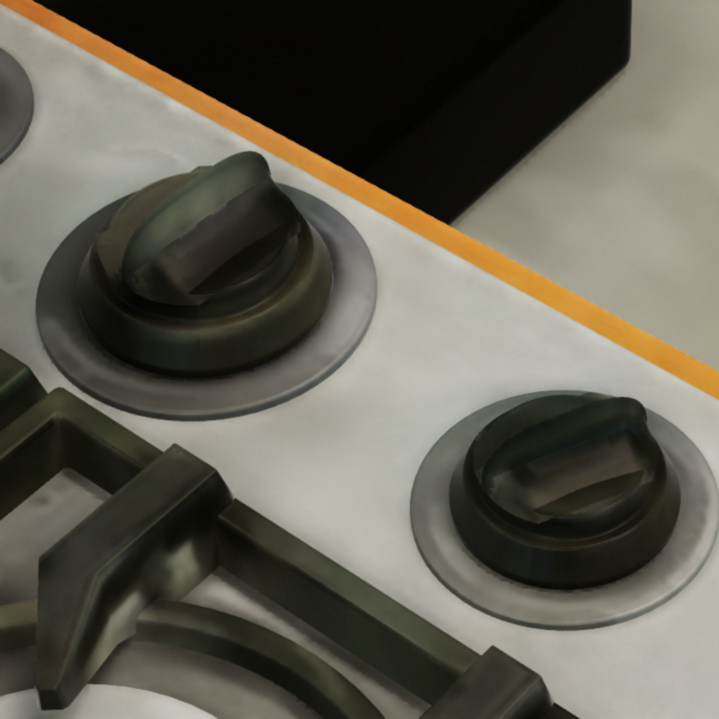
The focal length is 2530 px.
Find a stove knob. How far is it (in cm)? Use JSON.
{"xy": [154, 307], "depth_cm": 42.7}
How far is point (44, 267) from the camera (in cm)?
45.2
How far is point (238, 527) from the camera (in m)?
0.40
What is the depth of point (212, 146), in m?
0.47
